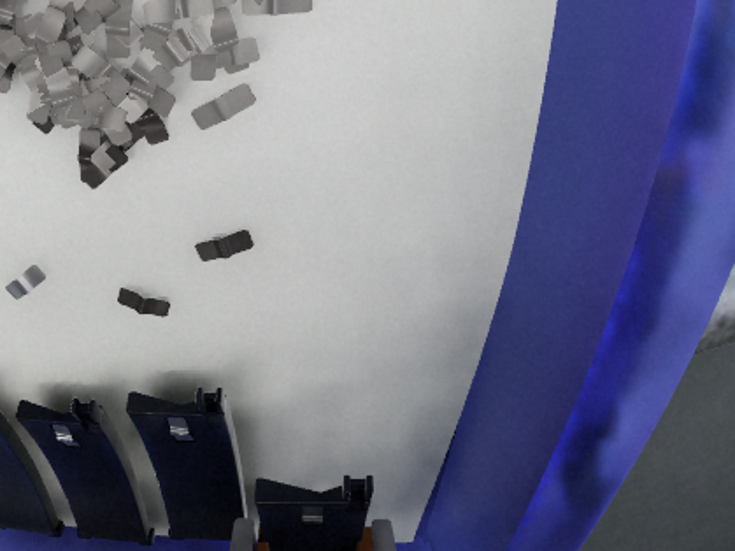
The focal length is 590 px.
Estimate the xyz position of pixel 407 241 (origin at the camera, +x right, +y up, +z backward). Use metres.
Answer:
(0.007, 0.006, -0.099)

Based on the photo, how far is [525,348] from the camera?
0.323ft

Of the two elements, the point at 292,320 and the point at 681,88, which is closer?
the point at 681,88

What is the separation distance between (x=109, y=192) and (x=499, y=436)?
83mm

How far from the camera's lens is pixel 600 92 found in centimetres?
7.2

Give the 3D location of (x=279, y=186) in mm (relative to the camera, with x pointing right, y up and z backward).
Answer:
(-14, 14, -92)

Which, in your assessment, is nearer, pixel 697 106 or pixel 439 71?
pixel 697 106

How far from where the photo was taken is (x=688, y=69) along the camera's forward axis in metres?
0.058

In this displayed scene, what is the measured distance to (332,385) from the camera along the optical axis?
0.116m

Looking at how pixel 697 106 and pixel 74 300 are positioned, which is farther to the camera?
pixel 74 300

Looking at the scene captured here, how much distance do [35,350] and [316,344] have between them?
0.190ft

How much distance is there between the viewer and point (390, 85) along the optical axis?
8.4 cm

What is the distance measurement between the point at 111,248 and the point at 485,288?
66mm

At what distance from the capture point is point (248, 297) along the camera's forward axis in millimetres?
103

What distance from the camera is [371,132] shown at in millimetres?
88

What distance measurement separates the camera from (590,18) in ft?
0.231

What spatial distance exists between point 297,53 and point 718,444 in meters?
1.629
